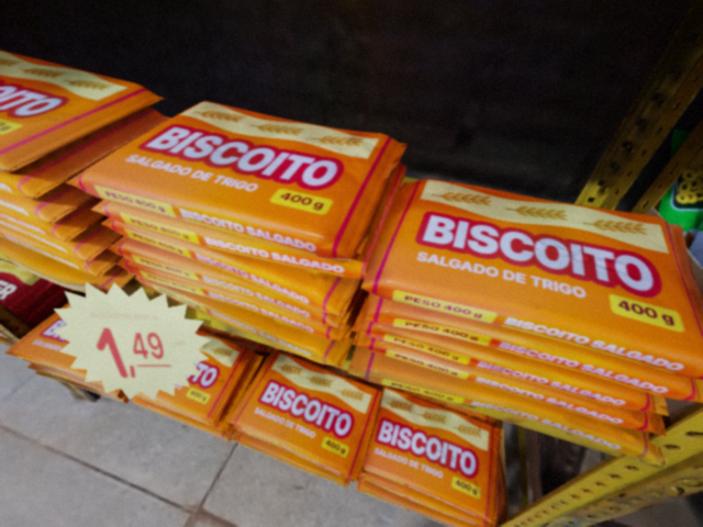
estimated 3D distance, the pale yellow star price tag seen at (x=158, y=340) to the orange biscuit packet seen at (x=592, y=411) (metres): 0.375
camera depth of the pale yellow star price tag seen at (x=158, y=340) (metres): 0.340
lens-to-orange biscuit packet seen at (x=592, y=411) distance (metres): 0.239
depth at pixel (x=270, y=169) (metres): 0.250
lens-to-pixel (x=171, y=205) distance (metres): 0.228
